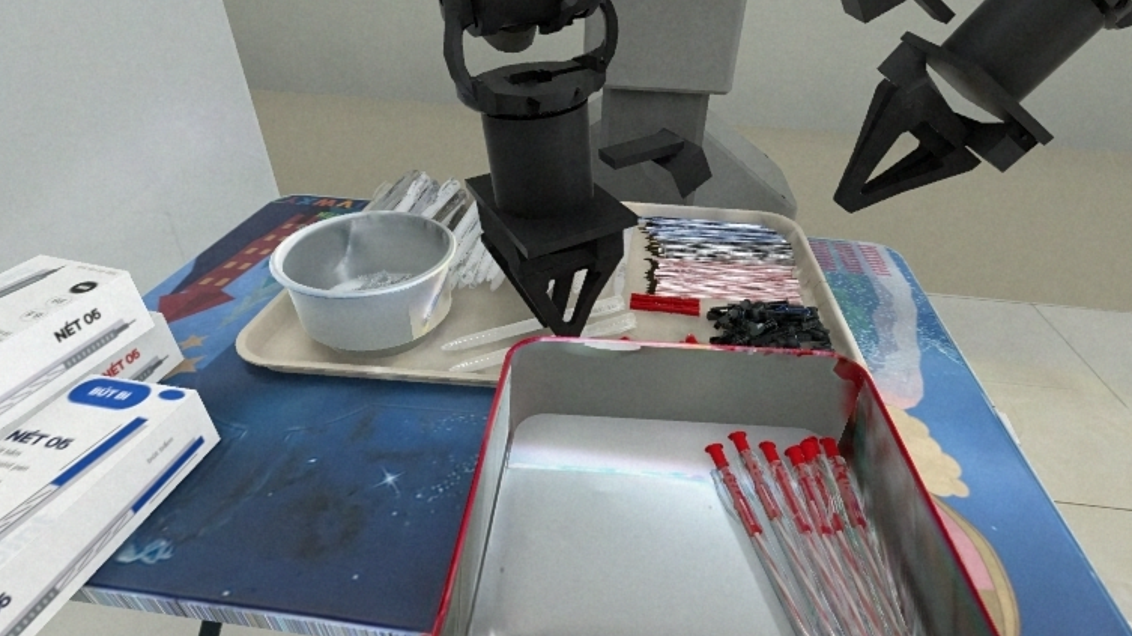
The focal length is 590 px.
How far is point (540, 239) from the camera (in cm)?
30.3
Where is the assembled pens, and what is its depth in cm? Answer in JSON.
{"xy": [844, 486], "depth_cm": 30.8}
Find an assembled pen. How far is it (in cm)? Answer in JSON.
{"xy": [826, 539], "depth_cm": 27.6}
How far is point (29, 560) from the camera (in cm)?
23.9
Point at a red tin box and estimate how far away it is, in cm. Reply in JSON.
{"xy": [639, 618], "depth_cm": 25.6}
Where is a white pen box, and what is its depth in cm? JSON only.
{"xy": [17, 551], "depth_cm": 23.5}
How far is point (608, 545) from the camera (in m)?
0.284
